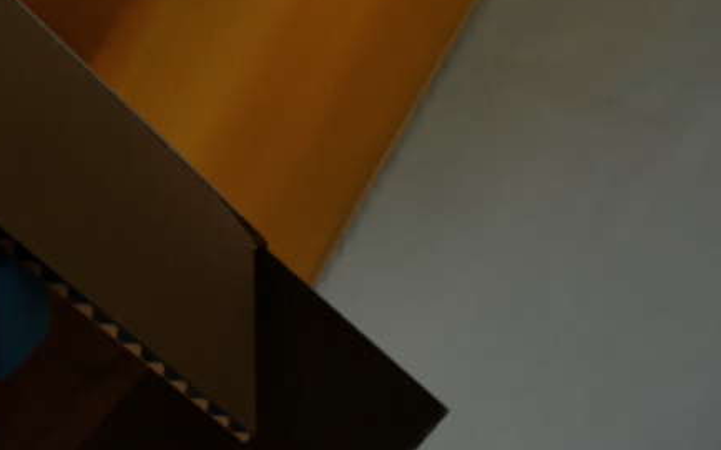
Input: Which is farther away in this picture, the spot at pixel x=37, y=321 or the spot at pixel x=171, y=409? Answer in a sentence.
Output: The spot at pixel x=171, y=409 is deeper.
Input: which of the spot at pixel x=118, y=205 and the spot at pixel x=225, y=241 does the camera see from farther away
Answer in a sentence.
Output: It would be the spot at pixel x=225, y=241.
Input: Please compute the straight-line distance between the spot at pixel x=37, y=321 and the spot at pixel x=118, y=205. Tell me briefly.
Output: Just about 1.2 in.
